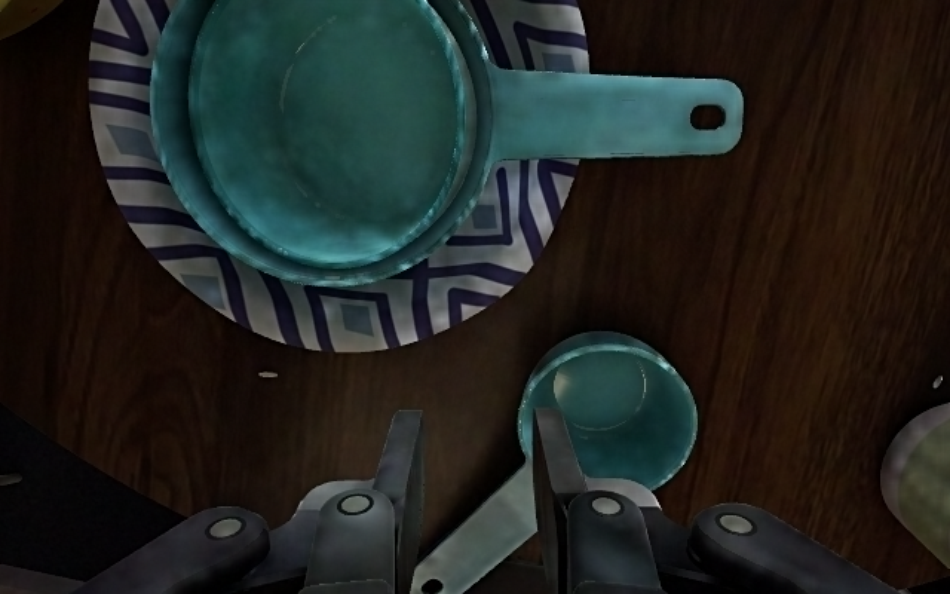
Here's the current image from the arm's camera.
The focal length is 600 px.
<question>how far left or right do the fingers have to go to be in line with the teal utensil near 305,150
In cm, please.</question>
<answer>left: 5.7 cm</answer>
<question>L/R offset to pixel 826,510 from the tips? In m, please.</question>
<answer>right: 0.147 m</answer>
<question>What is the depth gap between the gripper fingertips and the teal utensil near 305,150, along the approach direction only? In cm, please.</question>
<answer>approximately 7.6 cm</answer>
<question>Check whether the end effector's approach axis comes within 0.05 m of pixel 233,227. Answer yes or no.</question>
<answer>no</answer>
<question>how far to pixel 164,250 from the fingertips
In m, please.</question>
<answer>approximately 0.117 m</answer>
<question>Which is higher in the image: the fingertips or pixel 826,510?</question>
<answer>the fingertips</answer>
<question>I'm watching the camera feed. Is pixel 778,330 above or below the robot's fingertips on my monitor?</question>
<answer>above</answer>
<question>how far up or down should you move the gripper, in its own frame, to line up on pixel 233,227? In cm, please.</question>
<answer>up: 4.4 cm</answer>
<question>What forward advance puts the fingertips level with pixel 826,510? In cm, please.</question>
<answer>approximately 9.5 cm</answer>
